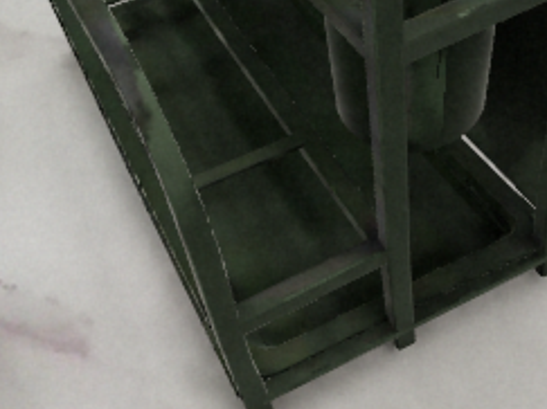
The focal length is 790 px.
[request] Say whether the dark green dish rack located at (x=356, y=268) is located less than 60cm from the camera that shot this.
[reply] yes
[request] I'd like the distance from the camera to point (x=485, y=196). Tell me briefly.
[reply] Depth: 43.3cm.
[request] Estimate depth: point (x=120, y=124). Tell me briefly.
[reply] 41.7cm, roughly.
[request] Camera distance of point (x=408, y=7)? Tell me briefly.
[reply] Approximately 27.4cm.
